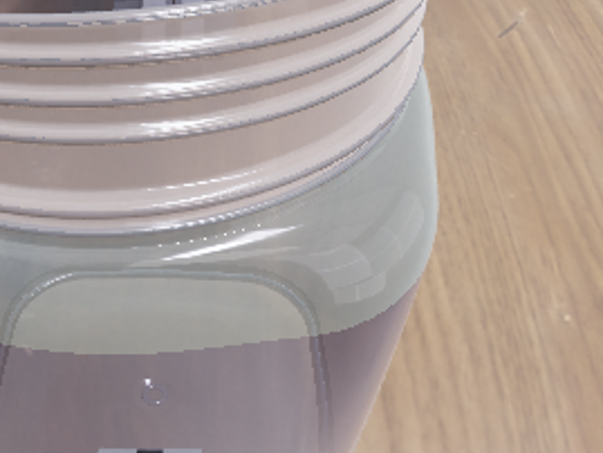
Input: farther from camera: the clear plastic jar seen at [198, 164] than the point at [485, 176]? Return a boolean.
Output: False
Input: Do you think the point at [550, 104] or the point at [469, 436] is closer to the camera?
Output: The point at [469, 436]
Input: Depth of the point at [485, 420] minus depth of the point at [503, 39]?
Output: -133 mm
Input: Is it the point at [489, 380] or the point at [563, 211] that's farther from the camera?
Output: The point at [563, 211]
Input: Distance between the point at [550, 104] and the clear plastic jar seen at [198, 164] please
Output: 255 mm
